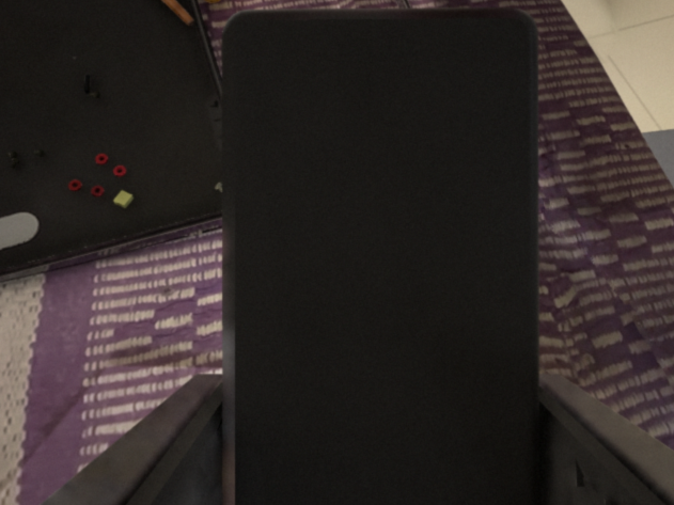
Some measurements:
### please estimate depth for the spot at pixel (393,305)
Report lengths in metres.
About 0.072 m from the camera.

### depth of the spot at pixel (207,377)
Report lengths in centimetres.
Depth: 8.7 cm.

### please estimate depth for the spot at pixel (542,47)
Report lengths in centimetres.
I'd estimate 31.1 cm.

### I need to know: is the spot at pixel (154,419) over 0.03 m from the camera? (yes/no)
Yes

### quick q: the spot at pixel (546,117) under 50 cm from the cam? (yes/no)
Yes

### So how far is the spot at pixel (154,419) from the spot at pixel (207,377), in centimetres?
Around 1.7 cm.

